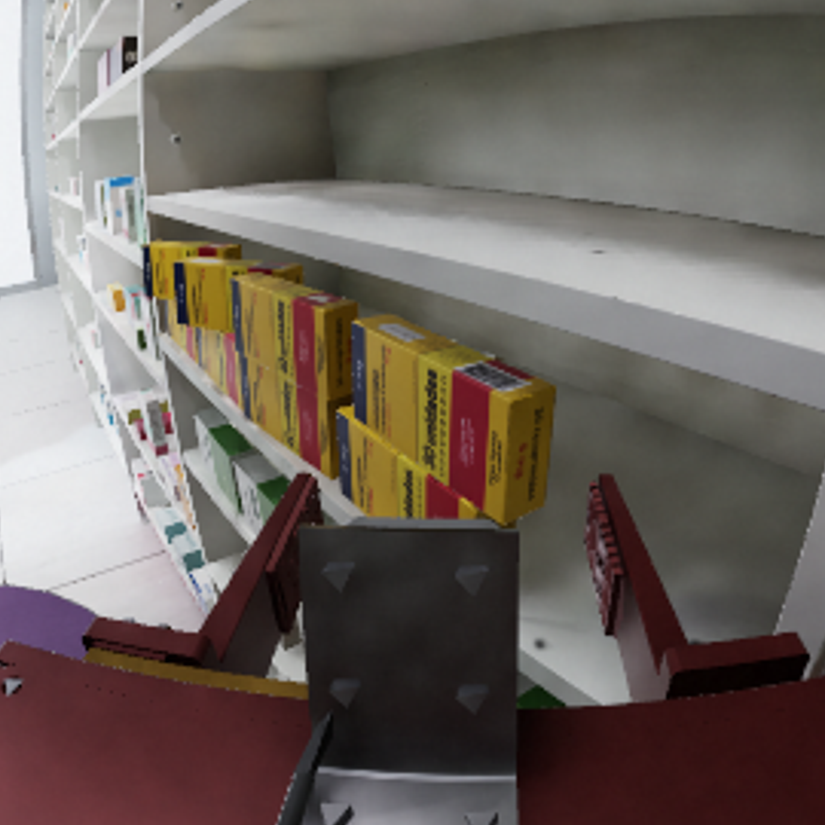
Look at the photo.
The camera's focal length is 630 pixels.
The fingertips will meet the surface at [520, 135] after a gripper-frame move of 36 mm right, 104 mm up and 361 mm forward.
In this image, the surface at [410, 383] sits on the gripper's left.
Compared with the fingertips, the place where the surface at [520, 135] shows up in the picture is higher.
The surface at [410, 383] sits 266 mm from the camera.
